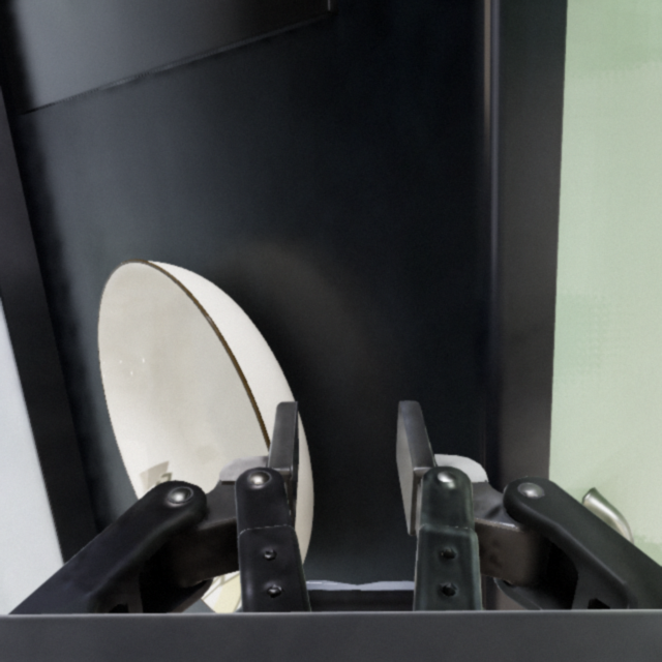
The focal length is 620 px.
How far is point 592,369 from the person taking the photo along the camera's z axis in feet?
0.896

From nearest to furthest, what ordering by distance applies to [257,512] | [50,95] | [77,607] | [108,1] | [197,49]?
[77,607]
[257,512]
[197,49]
[108,1]
[50,95]

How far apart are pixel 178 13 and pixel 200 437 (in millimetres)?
233

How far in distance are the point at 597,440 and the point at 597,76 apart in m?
0.159

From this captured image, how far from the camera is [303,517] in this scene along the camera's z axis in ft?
0.878

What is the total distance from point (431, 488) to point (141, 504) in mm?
66

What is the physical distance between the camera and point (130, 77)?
0.338 metres

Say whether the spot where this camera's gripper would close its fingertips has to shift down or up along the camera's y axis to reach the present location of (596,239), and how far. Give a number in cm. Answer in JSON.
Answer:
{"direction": "up", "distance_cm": 6.7}

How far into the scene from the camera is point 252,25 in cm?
24.3

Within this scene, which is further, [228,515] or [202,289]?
[202,289]

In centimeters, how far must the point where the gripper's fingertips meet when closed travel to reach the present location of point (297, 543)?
7.3

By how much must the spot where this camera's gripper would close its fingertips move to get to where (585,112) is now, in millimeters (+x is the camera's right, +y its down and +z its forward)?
(90, -111, 38)

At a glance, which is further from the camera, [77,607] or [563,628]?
[77,607]

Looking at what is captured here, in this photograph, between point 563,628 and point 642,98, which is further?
point 642,98

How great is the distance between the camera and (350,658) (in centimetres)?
2.0

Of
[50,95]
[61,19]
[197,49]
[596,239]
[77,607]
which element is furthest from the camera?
[50,95]

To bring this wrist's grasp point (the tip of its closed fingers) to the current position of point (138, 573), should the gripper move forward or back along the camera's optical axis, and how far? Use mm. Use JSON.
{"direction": "back", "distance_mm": 67}

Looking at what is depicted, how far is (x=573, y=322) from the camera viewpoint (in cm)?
25.5

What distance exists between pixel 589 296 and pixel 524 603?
0.153 meters

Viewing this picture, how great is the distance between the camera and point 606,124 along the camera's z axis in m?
0.243

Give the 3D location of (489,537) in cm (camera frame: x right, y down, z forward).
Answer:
(3.6, 4.7, 14.2)

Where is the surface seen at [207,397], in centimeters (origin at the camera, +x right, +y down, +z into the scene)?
(-7.2, 3.9, 36.1)

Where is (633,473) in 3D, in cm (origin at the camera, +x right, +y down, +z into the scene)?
(15.8, 7.4, 32.4)

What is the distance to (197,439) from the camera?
1.276 feet

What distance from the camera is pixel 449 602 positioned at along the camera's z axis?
0.108 metres

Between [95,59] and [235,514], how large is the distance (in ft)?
1.061

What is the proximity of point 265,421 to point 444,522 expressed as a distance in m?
0.129
